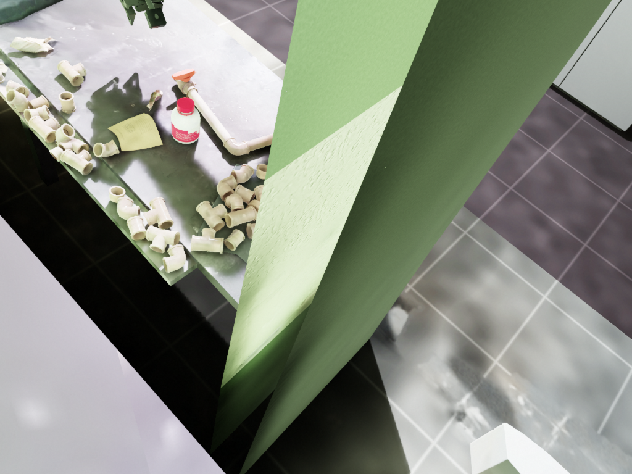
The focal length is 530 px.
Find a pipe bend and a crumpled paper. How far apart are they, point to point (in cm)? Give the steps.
Pipe bend: at (103, 150), depth ≈ 125.2 cm
Crumpled paper: at (32, 44), depth ≈ 142.1 cm
Difference across the image ≈ 40.9 cm
Depth difference = 142.1 - 125.2 = 16.9 cm
Straight-line distance = √(difference across the image² + depth difference²) = √(40.9² + 16.9²) = 44.3 cm
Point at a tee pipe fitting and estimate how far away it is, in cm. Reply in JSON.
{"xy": [158, 235], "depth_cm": 116.8}
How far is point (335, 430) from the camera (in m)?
1.753
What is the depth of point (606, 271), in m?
2.409
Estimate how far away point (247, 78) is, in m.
1.557
